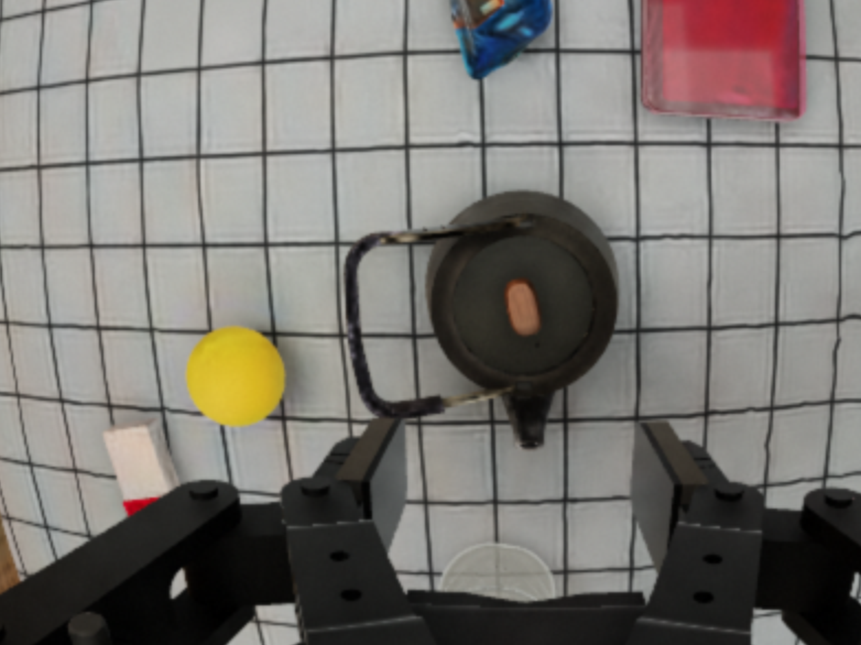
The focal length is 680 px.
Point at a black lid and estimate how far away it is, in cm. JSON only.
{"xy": [511, 296], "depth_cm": 27.8}
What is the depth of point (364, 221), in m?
0.339
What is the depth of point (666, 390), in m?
0.344
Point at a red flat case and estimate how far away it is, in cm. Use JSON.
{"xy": [747, 45], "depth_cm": 31.5}
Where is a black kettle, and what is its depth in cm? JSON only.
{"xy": [527, 208], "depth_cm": 29.2}
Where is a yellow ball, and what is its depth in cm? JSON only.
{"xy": [252, 377], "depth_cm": 30.1}
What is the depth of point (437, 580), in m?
0.353
